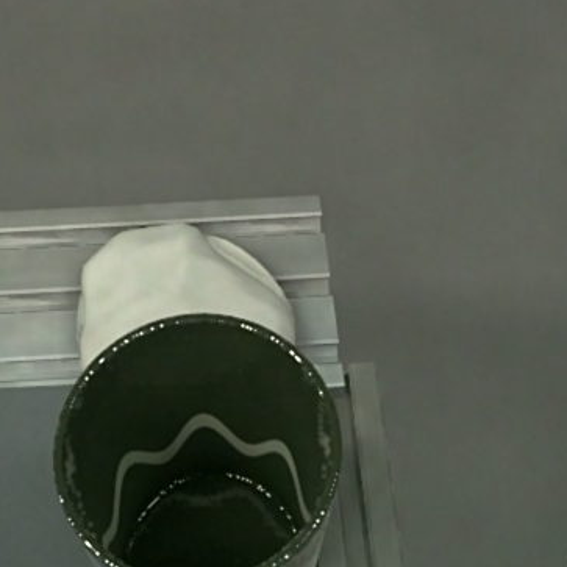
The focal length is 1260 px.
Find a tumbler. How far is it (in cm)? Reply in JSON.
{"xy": [206, 425], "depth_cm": 42.2}
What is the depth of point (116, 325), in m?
0.470
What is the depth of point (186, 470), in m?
0.442
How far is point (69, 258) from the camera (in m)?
0.509
